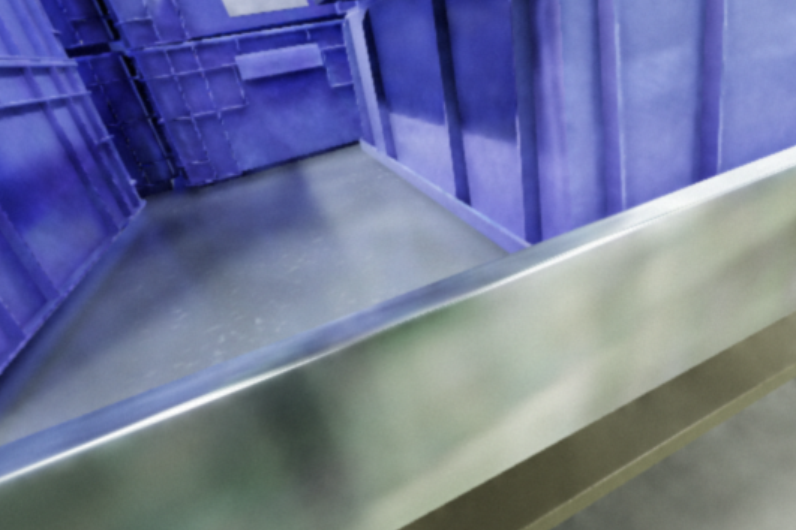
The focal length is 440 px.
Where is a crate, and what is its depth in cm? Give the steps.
Location: (200, 96)
Edges: (236, 34), (258, 171)
Span in the image = √((258 - 236)² + (171 - 34)²) = 139 px
Real span ≈ 16.9 cm
Distance = focal length × real span / span in the image = 440 × 16.9 / 139 = 53.5 cm
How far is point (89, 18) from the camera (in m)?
0.499
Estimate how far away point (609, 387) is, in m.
0.216
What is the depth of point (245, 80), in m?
0.549
